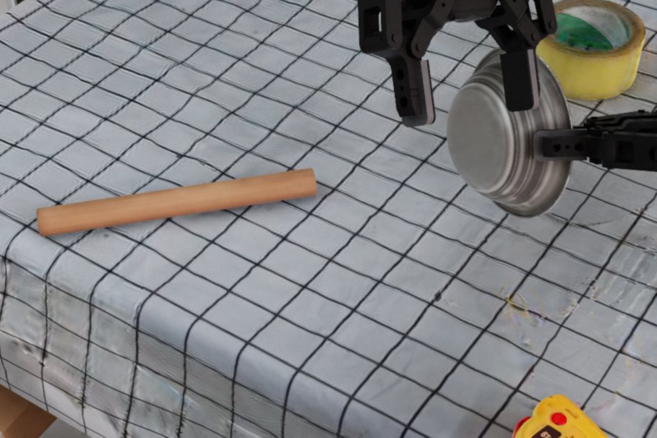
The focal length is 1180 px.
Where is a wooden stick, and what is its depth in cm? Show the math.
Position in the image: (186, 205)
Edge pixels: (37, 222), (315, 181)
Size in pixels = √((315 − 37)² + (222 − 181)²) = 281 px
Physical size ≈ 23.8 cm
Depth = focal length × physical size ÷ size in pixels = 1180 × 23.8 ÷ 281 = 99.9 cm
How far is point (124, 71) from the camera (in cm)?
118.8
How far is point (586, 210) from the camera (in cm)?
101.6
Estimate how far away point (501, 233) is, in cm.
99.8
